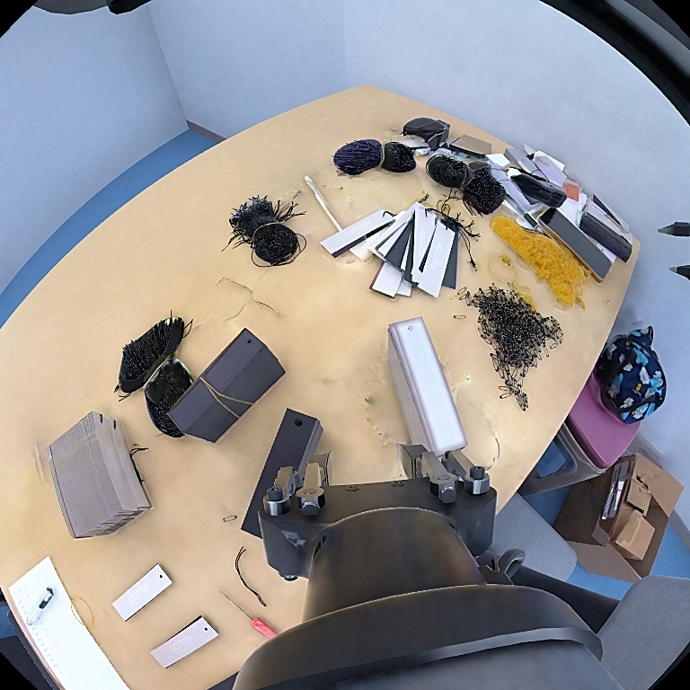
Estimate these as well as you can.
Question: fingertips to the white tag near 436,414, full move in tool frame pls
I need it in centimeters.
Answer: right by 6.3, up by 1.9, forward by 3.6

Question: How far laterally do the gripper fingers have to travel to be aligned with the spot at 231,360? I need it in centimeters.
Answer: left by 13.3

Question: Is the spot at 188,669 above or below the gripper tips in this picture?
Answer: below

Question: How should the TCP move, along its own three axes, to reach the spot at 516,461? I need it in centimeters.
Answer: right by 19.5, down by 6.1, forward by 11.4

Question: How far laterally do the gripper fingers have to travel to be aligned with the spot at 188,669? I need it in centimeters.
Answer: left by 21.9

